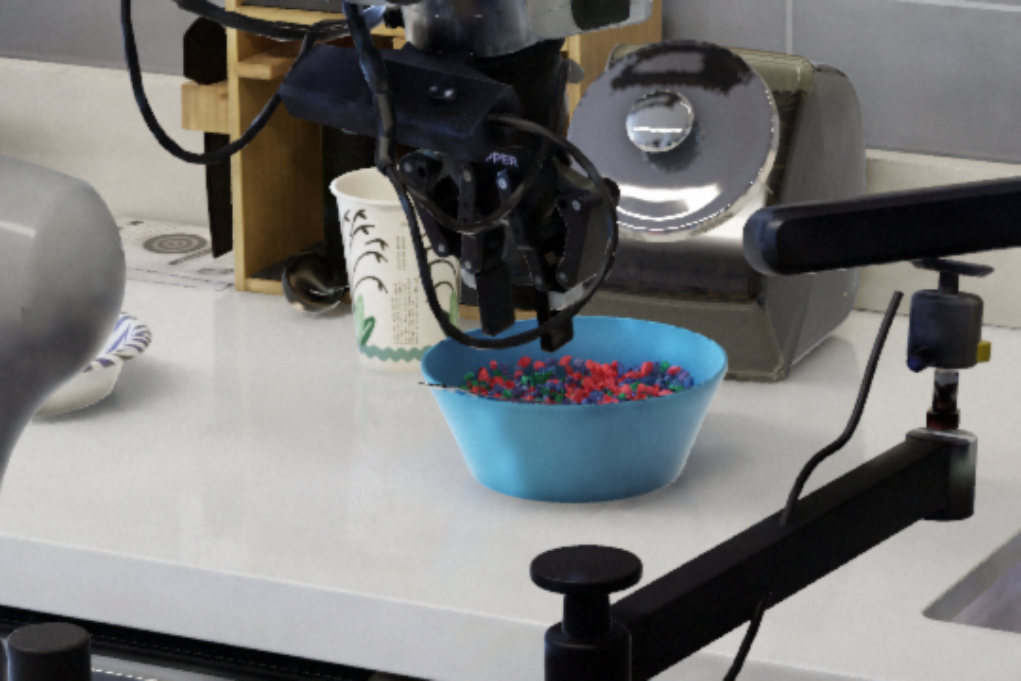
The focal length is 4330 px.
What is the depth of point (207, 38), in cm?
281.4
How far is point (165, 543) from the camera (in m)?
2.362
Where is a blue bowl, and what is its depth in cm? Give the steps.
Position in the image: (501, 430)
Opposite edges: (441, 409), (709, 409)
Span in the image = 709 − 441 = 268 px
Real span ≈ 14.9 cm
Distance from the camera = focal length × real span / span in the image = 4330 × 14.9 / 268 = 240.7 cm
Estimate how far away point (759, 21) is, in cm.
275.6
